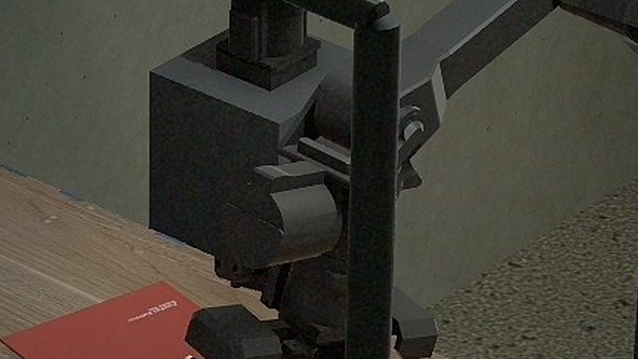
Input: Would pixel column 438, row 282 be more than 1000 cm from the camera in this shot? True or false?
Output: false
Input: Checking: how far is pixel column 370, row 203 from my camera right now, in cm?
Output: Roughly 219 cm.
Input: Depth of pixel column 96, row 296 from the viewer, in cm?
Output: Around 346 cm.
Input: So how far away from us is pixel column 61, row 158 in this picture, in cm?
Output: 449 cm.
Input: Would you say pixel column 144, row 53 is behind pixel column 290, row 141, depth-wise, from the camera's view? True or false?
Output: true
